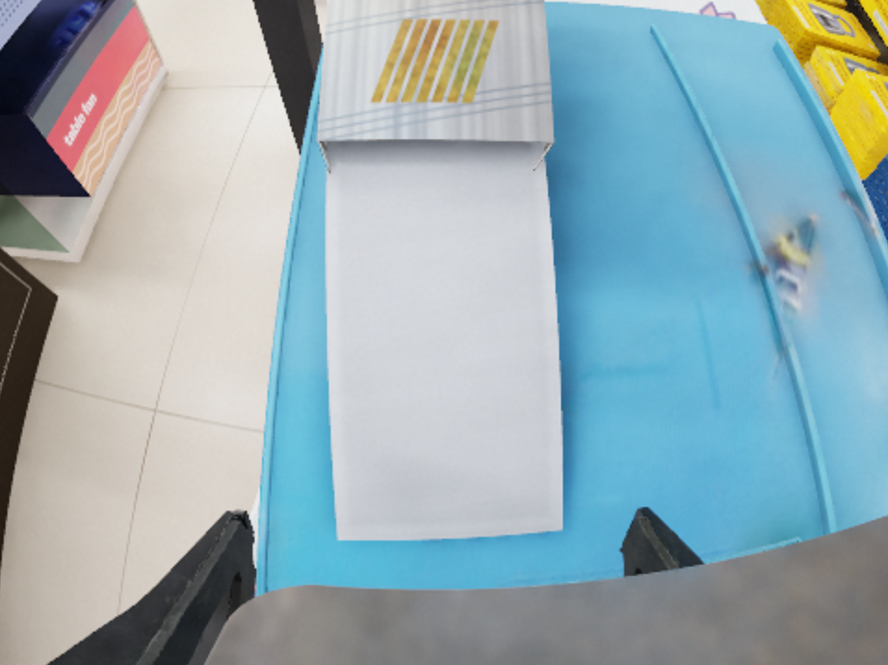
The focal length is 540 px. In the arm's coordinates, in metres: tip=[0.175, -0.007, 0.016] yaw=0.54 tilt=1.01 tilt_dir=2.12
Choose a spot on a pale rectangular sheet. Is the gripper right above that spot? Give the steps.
Pale rectangular sheet: at (469, 457)
Going straight down, the gripper lands at: (438, 537)
Gap right in the picture: about 0.010 m
Gap up in the picture: about 0.027 m
Picture right, in the arm's axes = (cos(yaw), sin(yaw)) = (cos(0.54), sin(0.54)) = (0.858, 0.514)
Picture up, in the arm's axes = (-sin(yaw), cos(yaw)) = (-0.514, 0.858)
Move = gap right * picture right + gap up * picture up = 0.010 * (0.858, 0.514) + 0.027 * (-0.514, 0.858) = (-0.005, 0.028) m
Target = tip + move = (0.175, -0.007) + (-0.005, 0.028) = (0.170, 0.021) m
Length of the move = sqrt((-0.005)^2 + 0.028^2) = 0.028 m
Lined up (within 0.02 m)? 0.028 >= 0.02, so no
